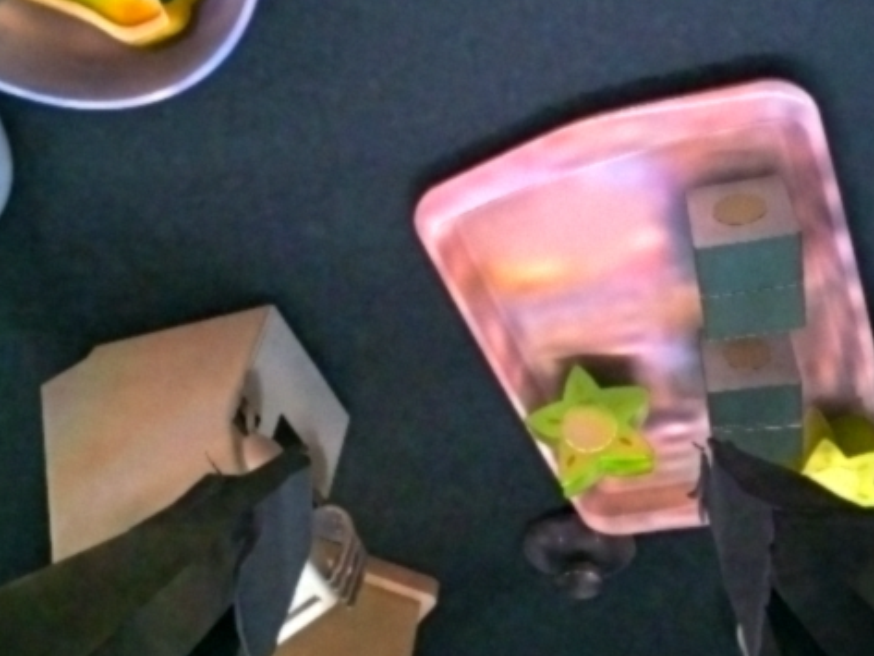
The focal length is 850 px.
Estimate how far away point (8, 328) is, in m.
0.380
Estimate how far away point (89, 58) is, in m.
0.260
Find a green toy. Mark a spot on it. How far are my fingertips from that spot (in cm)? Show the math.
Where the fingertips would meet: pixel (501, 466), depth ≈ 12.8 cm
Green toy: pixel (595, 444), depth ≈ 34.1 cm
Forward = object depth − fingertip depth = 34.1 − 12.8 = 21.3 cm
Right of the fingertips ≈ 3.1 cm
Down from the fingertips ≈ 4.2 cm
Total distance = √(forward² + right² + down²) = √(21.3² + 3.1² + 4.2²) = 21.9 cm
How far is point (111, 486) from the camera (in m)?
0.294
